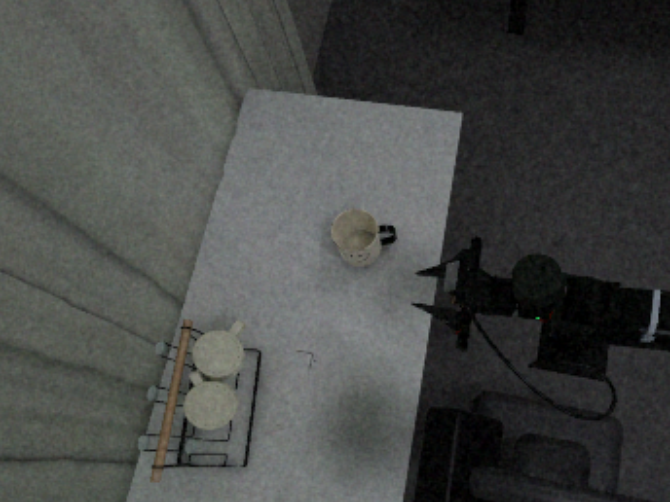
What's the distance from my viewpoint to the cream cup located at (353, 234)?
3.4 ft
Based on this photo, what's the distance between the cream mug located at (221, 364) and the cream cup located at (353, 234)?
1.3 ft
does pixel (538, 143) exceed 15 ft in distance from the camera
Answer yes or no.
No
